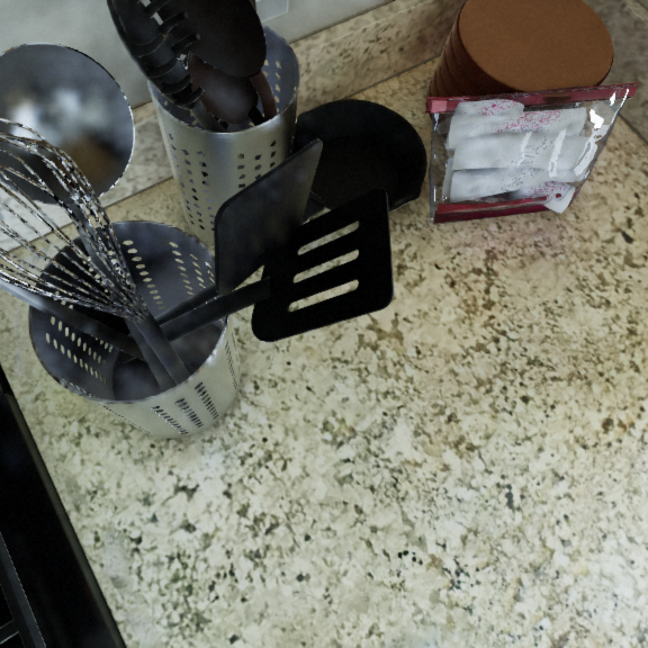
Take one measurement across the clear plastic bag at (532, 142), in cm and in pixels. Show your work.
True size ~ 12.7 cm
Opposite edges: (529, 91), (538, 212)
Apparent size = sqrt((538 - 529)**2 + (212 - 91)**2) = 121 px
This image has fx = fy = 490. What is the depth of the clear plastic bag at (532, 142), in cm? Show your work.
Distance from the camera = focal length * true size / apparent size = 490 * 12.7 / 121 = 51.4 cm
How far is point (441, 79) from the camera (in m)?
0.55
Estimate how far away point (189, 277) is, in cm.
39.5
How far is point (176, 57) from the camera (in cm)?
24.0
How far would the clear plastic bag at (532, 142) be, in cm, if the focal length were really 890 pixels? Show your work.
Distance from the camera = focal length * true size / apparent size = 890 * 12.7 / 121 = 93.4 cm
